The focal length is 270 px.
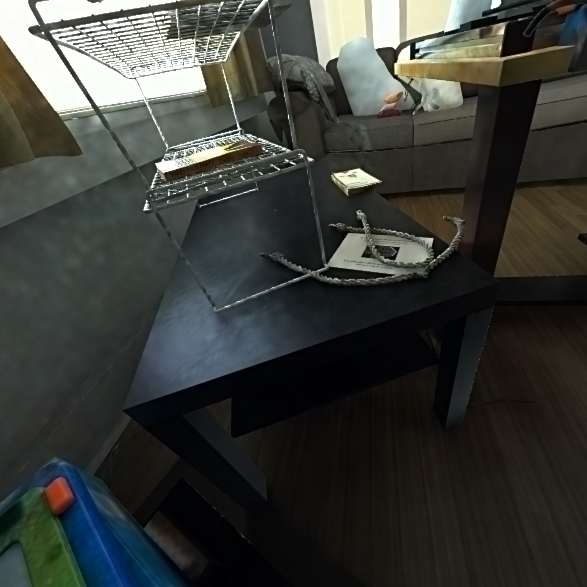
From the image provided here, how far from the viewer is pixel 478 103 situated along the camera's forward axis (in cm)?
56.4

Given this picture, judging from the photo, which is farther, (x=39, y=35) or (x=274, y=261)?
(x=274, y=261)

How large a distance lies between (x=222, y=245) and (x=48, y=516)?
0.50m

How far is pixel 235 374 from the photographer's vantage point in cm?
38.1

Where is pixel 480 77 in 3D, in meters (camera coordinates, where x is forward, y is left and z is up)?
(0.329, -0.268, 0.311)

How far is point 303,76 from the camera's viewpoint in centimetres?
141.7

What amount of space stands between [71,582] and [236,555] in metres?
0.34

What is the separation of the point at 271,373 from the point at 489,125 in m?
0.67

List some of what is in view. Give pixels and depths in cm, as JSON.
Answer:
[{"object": "white rope", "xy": [457, 221], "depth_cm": 52.2}, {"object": "white wire shelf rack", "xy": [153, 208], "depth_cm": 37.2}, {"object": "white paper", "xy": [361, 256], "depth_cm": 49.8}, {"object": "book", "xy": [171, 173], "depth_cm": 46.5}]

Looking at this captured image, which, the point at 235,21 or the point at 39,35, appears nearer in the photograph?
the point at 39,35

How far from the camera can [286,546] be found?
596mm

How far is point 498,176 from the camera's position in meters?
0.55

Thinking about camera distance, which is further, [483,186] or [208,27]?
[483,186]

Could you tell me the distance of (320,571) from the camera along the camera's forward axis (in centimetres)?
55.4

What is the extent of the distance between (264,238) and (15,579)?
561 mm

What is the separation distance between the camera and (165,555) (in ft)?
1.27

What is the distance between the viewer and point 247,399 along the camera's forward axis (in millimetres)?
611

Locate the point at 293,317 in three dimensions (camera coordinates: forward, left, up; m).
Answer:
(0.426, -0.003, -0.034)
